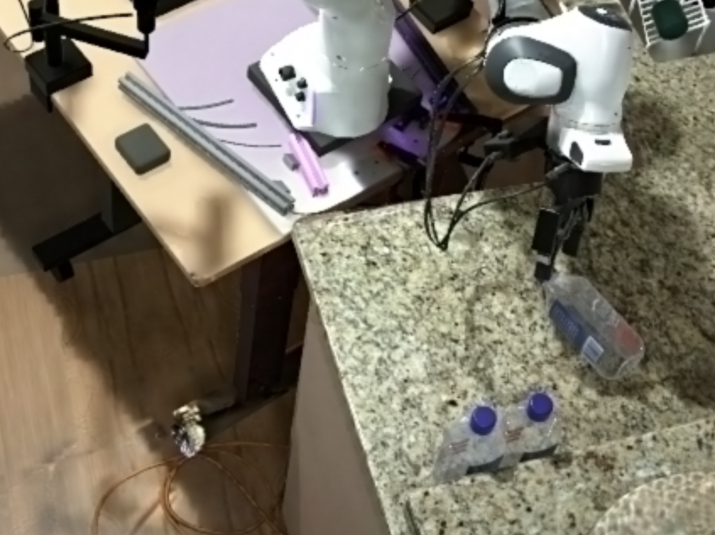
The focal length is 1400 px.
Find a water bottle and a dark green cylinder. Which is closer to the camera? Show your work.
Water bottle: at (587, 323), depth ≈ 184.3 cm
Dark green cylinder: at (670, 9), depth ≈ 229.4 cm
Depths: 184.3 < 229.4
Closer to the camera: water bottle
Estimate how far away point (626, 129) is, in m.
2.166
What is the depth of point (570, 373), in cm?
186.2
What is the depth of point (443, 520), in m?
1.589
